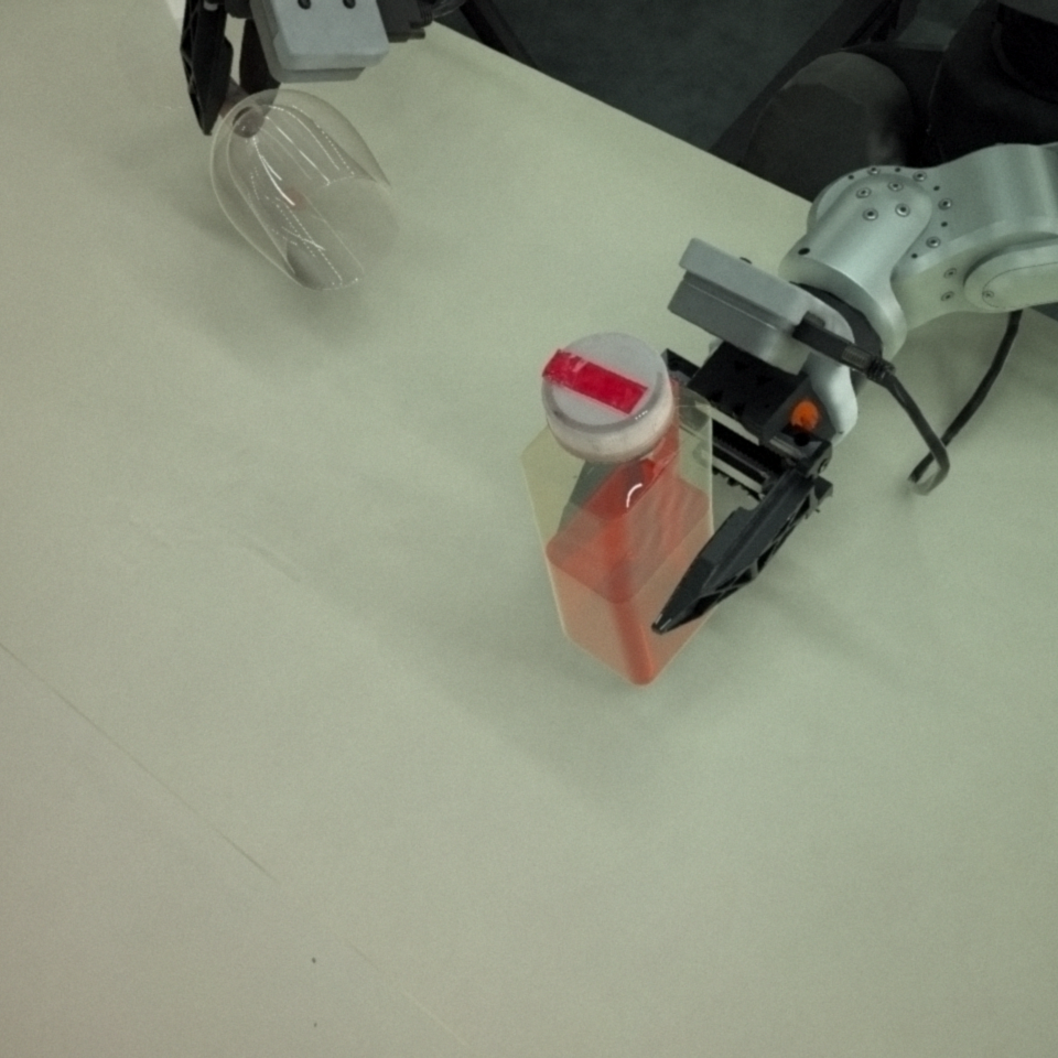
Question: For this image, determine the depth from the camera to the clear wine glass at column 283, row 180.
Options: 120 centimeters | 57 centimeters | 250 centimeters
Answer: 57 centimeters

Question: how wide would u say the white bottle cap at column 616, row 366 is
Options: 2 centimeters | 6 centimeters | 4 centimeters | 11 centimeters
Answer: 4 centimeters

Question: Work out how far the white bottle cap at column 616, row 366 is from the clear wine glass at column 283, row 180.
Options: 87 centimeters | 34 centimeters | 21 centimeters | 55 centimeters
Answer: 21 centimeters

